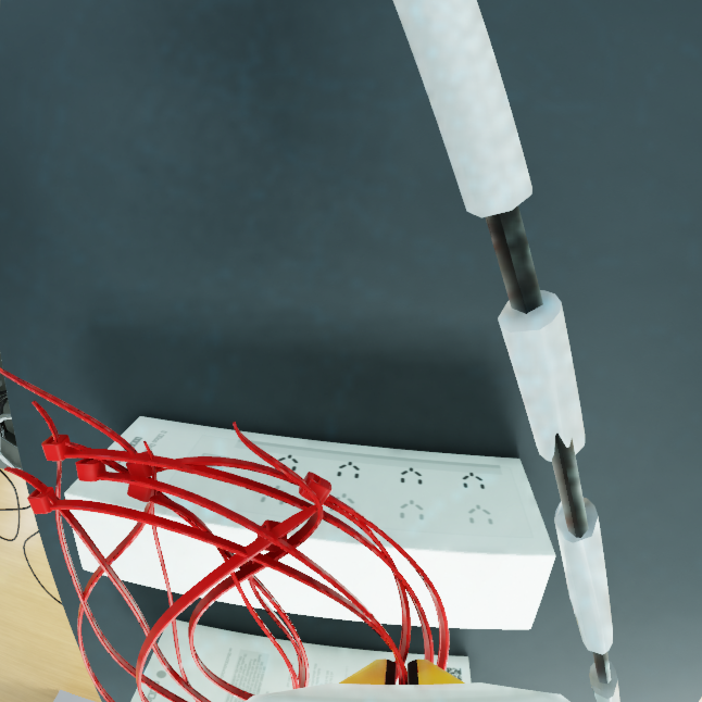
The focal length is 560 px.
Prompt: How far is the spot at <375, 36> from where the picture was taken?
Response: 29.5cm.

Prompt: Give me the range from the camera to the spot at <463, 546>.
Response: 27.8cm.

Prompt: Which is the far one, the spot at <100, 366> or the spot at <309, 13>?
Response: The spot at <100, 366>.

